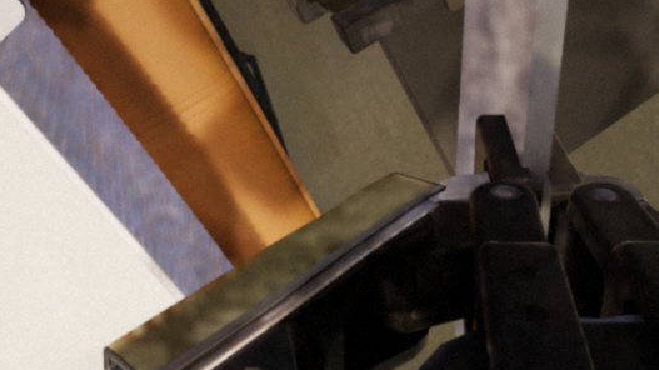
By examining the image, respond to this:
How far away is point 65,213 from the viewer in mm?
459

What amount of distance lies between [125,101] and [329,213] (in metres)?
0.38

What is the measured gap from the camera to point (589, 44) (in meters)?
0.47

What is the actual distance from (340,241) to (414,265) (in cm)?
2.0

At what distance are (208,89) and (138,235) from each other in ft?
0.62

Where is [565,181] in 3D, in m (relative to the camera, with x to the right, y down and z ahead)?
(0.045, -0.001, 0.136)

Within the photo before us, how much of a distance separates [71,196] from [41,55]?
0.416 feet

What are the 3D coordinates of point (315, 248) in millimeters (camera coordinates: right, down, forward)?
(-2, 9, 106)

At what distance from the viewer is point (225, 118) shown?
495mm

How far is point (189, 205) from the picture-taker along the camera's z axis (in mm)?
512

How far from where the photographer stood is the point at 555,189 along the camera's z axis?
13.5 centimetres

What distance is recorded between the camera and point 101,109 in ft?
1.30

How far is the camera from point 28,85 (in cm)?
29.6

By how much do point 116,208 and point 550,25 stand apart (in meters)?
0.23

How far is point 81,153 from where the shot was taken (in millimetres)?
307

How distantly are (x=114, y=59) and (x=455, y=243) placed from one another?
0.38 metres

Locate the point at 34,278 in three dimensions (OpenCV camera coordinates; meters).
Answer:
(-0.179, 0.056, 0.474)

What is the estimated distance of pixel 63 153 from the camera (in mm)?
284
